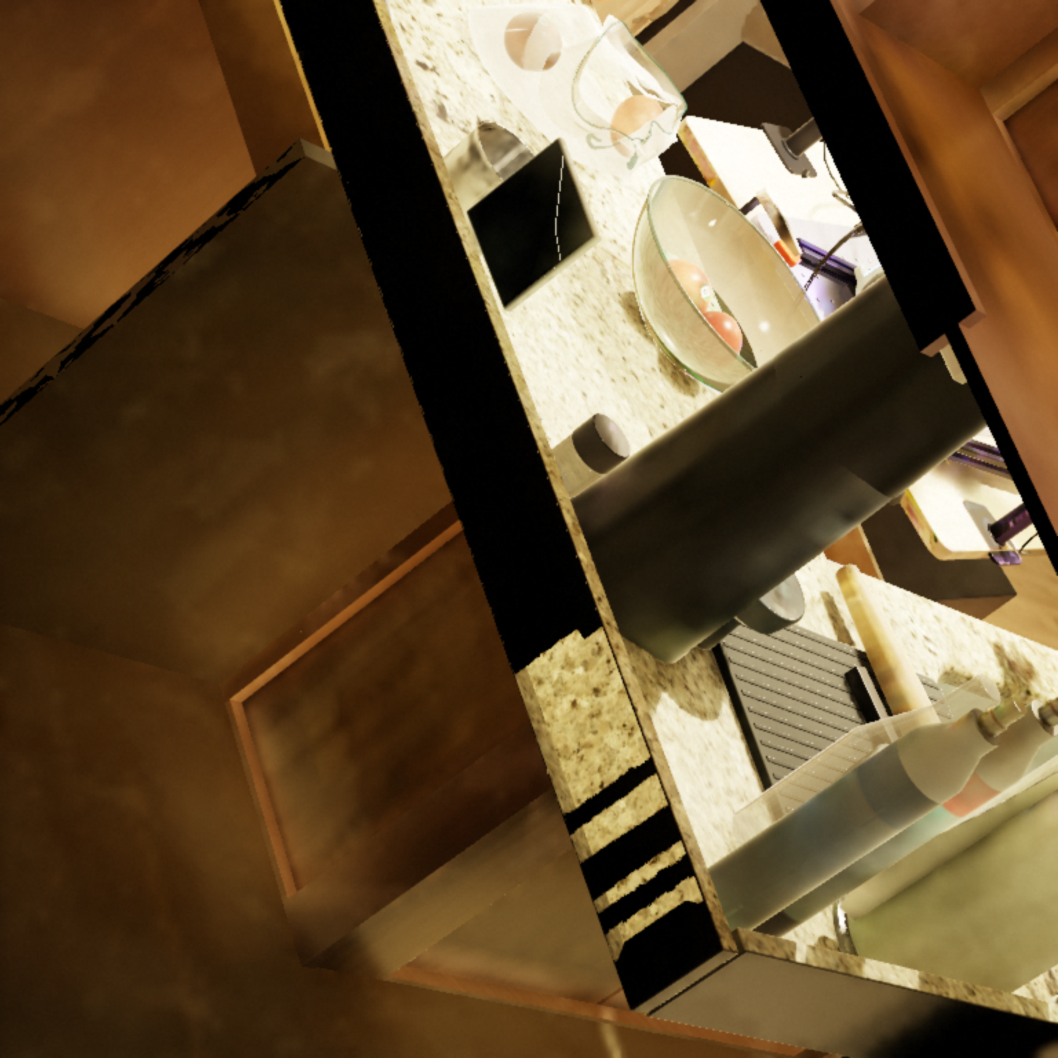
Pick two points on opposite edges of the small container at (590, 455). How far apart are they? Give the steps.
Actual size: about 4.8 cm
Edge pixels: (572, 432), (604, 474)
Size in pixels = sqrt((604 - 572)^2 + (474 - 432)^2) = 53 px
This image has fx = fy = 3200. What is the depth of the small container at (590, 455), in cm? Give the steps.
Depth = focal length * actual size / size in pixels = 3200 * 4.8 / 53 = 289.8 cm
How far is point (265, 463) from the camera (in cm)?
354.0
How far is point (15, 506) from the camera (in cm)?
346.6
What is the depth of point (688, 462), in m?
2.877
